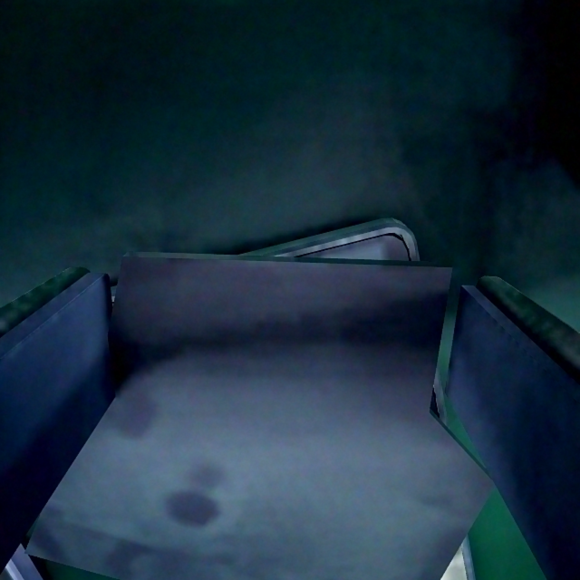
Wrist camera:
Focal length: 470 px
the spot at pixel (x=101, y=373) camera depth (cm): 7.4
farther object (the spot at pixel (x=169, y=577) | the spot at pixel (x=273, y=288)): spot at pixel (x=169, y=577)
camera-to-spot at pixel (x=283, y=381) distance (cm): 7.9
